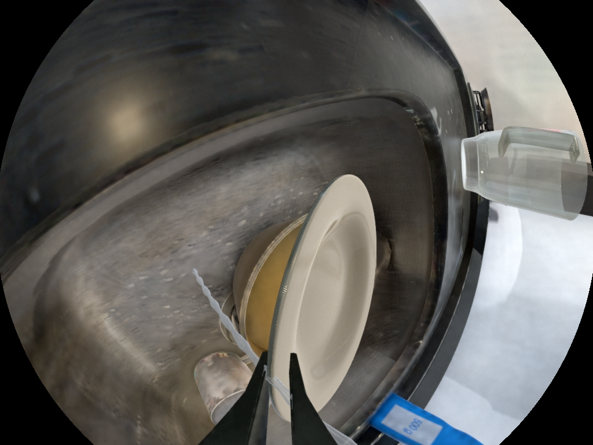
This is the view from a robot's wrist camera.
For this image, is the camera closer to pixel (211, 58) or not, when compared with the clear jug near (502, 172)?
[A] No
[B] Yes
B
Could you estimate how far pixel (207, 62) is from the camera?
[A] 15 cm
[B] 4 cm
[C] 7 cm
B
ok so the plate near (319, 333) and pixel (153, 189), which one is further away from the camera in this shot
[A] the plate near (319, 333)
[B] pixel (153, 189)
A
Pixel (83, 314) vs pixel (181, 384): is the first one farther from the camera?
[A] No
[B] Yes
A
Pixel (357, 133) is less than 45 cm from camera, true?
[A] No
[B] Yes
B
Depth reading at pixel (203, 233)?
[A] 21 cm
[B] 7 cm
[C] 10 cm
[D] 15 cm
A
